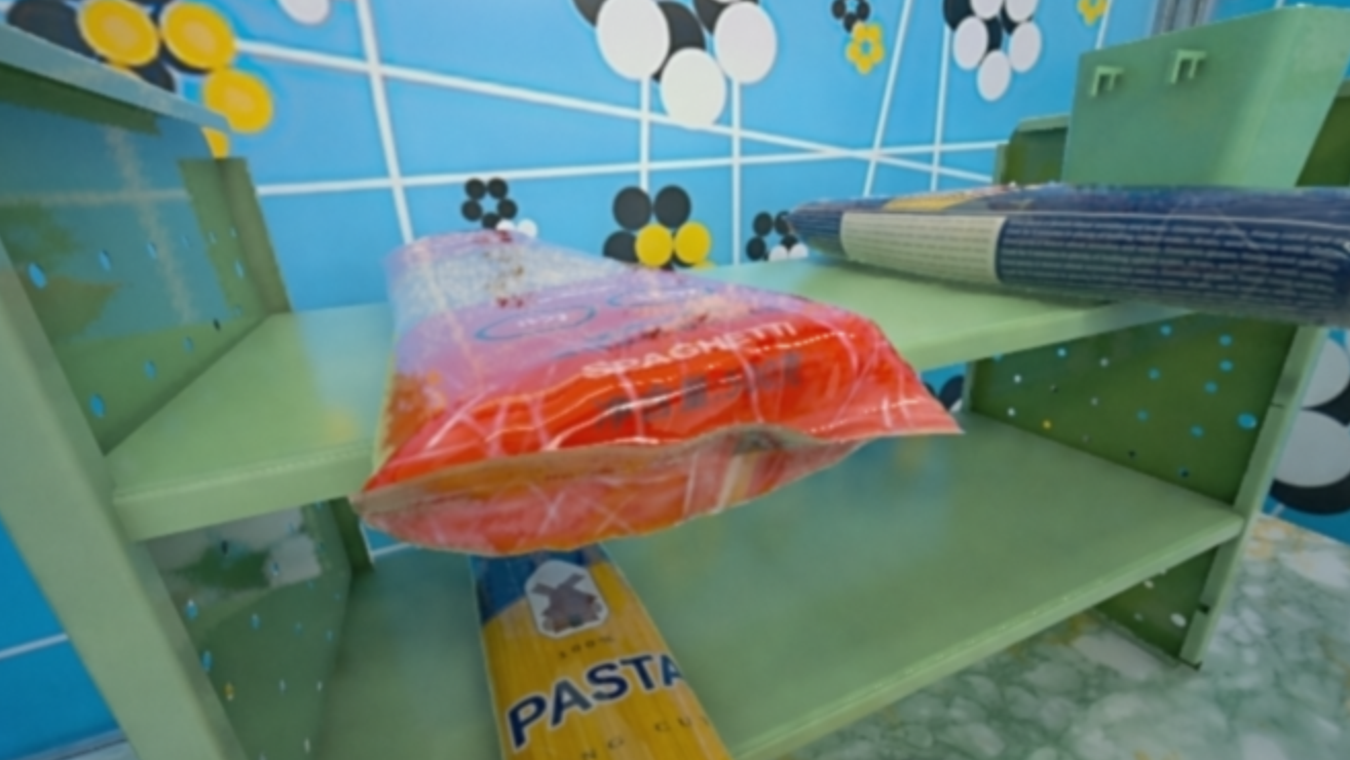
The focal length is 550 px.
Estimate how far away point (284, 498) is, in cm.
11.6
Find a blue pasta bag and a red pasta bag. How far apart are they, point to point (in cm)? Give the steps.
Blue pasta bag: at (1246, 251), depth ≈ 16.0 cm
Red pasta bag: at (559, 339), depth ≈ 8.2 cm
Gap in the image plane ≈ 18.8 cm
Depth gap = 16.0 - 8.2 = 7.8 cm
Distance = √(gap in the image plane² + depth gap²) = √(18.8² + 7.8²) = 20.4 cm
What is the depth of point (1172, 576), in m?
0.38
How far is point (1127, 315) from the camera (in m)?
0.21
